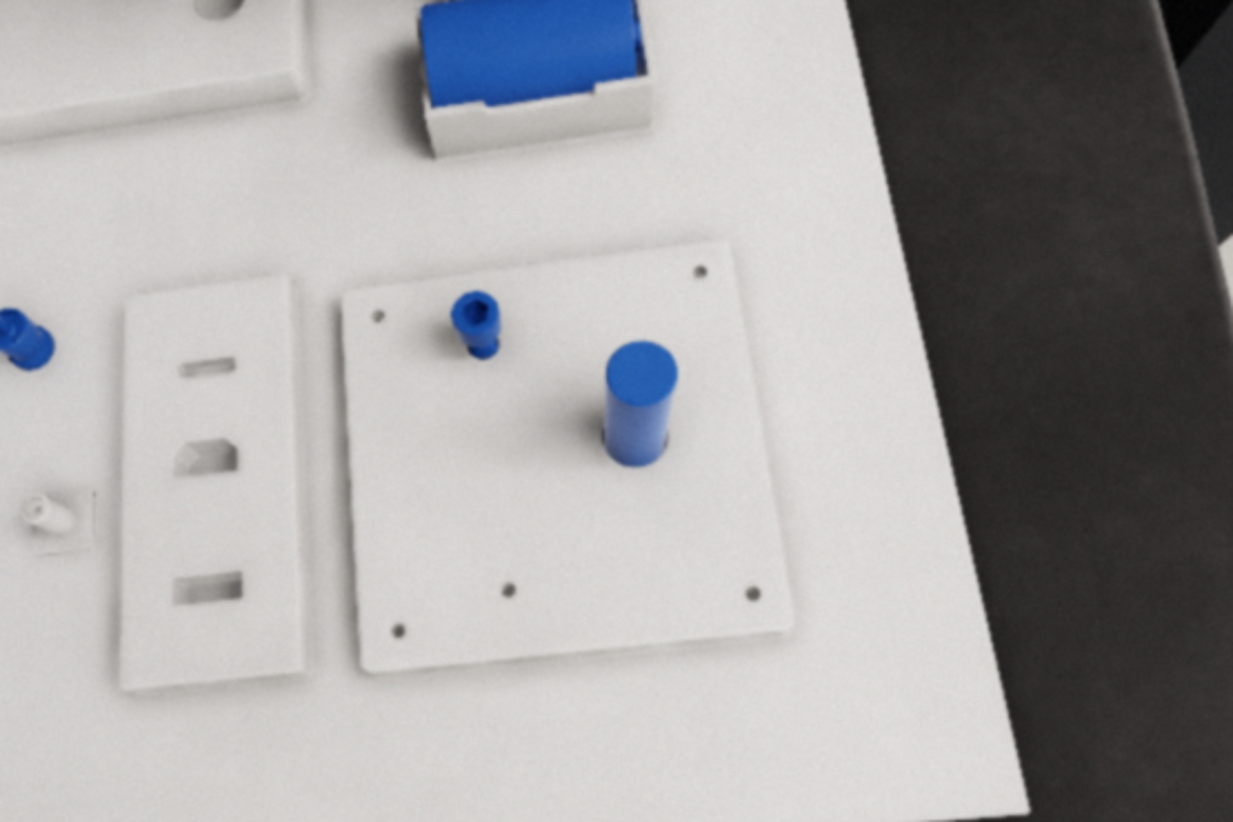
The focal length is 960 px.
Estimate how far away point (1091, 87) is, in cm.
28.2
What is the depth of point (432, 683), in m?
0.252
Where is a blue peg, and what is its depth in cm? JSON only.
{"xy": [627, 425], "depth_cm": 22.7}
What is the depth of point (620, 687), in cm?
24.7
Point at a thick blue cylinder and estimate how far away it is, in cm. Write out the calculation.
Location: (587, 43)
Edge pixels: (424, 61), (639, 27)
Apparent span = √((639 - 424)² + (61 - 27)²) = 218 px
Real span ≈ 5.9 cm
Distance from the camera = focal length × real span / apparent span = 960 × 5.9 / 218 = 26.0 cm
